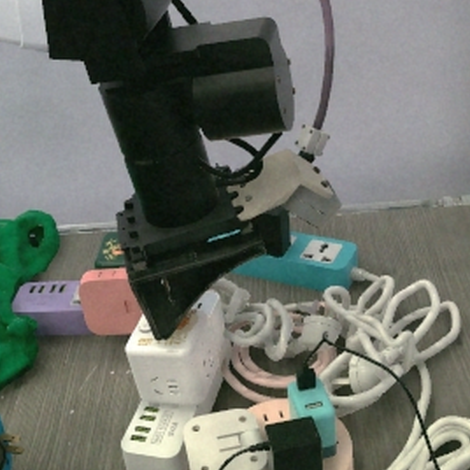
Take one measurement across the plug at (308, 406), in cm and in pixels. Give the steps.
Real size ≈ 6.2 cm
Edge pixels: (296, 380), (333, 455)
Size in pixels = √((333 - 296)² + (455 - 380)²) = 84 px
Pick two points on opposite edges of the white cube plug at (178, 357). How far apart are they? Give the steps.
Real size ≈ 7.5 cm
Edge pixels: (129, 363), (217, 354)
Size in pixels = √((217 - 129)² + (363 - 354)²) = 88 px
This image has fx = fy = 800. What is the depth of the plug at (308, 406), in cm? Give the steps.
Depth = focal length · real size / size in pixels = 800 · 6.2 / 84 = 59.0 cm
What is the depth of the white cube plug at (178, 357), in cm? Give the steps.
Depth = focal length · real size / size in pixels = 800 · 7.5 / 88 = 68.2 cm
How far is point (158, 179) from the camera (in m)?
0.538
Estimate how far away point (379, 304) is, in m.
0.702
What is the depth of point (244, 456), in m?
0.577
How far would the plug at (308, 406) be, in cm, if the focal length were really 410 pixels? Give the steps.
Depth = focal length · real size / size in pixels = 410 · 6.2 / 84 = 30.3 cm
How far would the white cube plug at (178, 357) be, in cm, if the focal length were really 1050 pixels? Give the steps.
Depth = focal length · real size / size in pixels = 1050 · 7.5 / 88 = 89.5 cm
